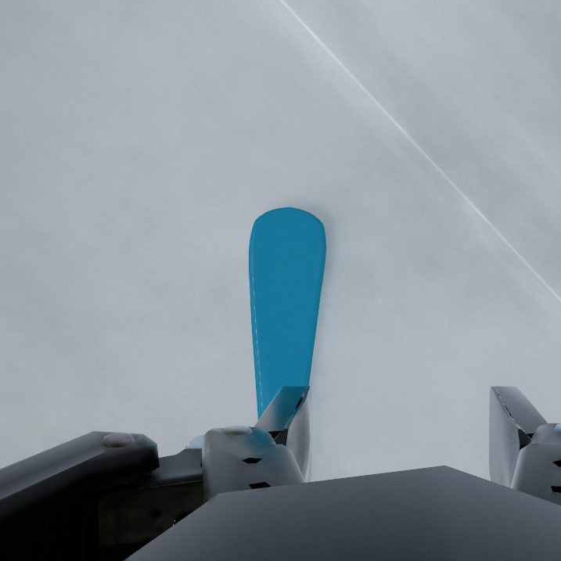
**Tell me the end-effector-frame translation to the blue plastic knife. Use centimeters.**
3.6 left, 1.1 up, 5.6 forward

**Tell me the end-effector-frame translation to pixel <447, 451>. Use centimeters.**
1.6 right, 2.7 down, 6.6 forward

**Tell me the end-effector-frame translation to pixel <81, 310>. Use centimeters.**
9.7 left, 2.1 up, 5.5 forward

